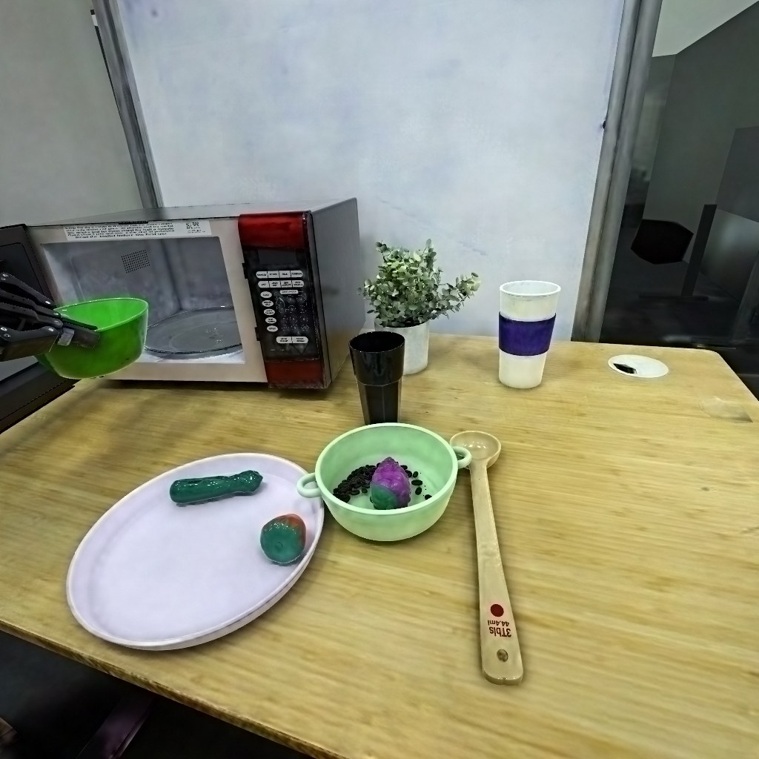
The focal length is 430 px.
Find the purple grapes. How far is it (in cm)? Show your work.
Pixel: (389, 491)
Edge pixels: (370, 483), (409, 483)
Apparent size = 409 - 370 = 39 px
True size ≈ 4.4 cm
Depth = focal length × true size / apparent size = 430 × 4.4 / 39 = 48.5 cm
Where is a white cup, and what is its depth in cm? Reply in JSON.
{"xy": [525, 301], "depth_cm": 63.0}
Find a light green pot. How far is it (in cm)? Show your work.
Pixel: (368, 442)
Edge pixels: (326, 446), (444, 509)
Apparent size = √((444 - 326)² + (509 - 446)²) = 134 px
True size ≈ 15.3 cm
Depth = focal length × true size / apparent size = 430 × 15.3 / 134 = 49.1 cm
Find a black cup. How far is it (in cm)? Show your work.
Pixel: (385, 380)
Edge pixels: (356, 379), (402, 376)
Apparent size = √((402 - 356)² + (379 - 376)²) = 46 px
True size ≈ 6.3 cm
Depth = focal length × true size / apparent size = 430 × 6.3 / 46 = 58.9 cm
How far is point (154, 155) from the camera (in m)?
1.028
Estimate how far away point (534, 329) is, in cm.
64.6
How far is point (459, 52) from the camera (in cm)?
77.2
